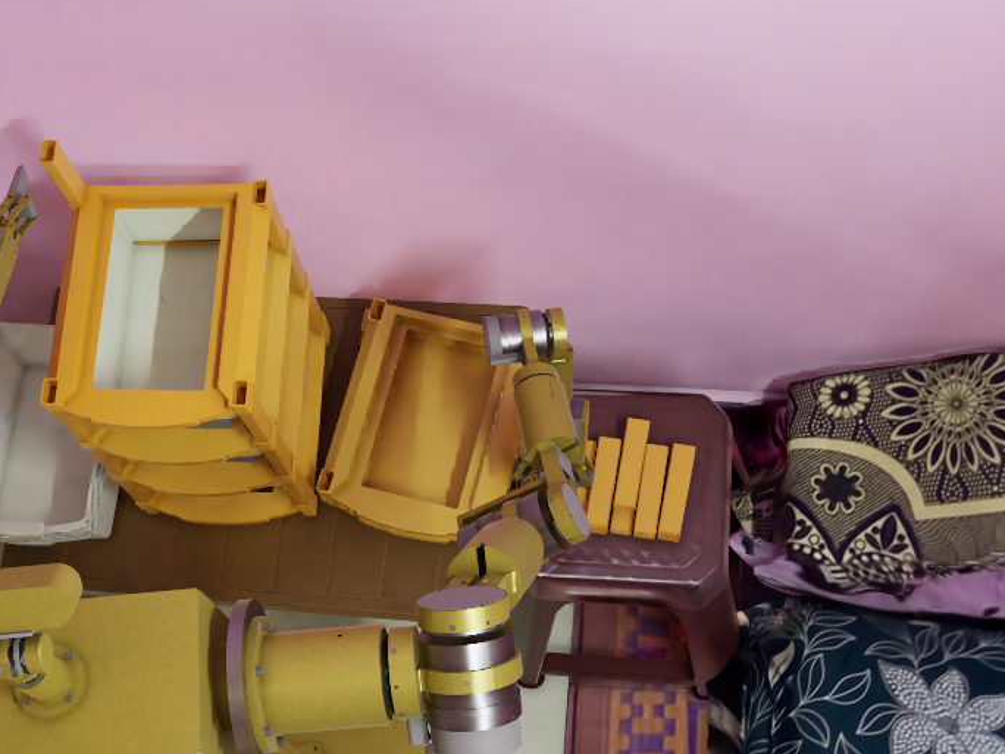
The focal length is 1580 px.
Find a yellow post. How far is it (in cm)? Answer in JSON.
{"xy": [638, 438], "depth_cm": 236.0}
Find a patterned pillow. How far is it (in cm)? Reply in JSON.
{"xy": [1002, 476], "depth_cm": 244.4}
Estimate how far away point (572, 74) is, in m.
1.909
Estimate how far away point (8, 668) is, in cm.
141.9
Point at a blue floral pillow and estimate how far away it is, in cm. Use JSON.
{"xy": [917, 729], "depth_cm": 243.3}
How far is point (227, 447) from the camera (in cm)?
218.4
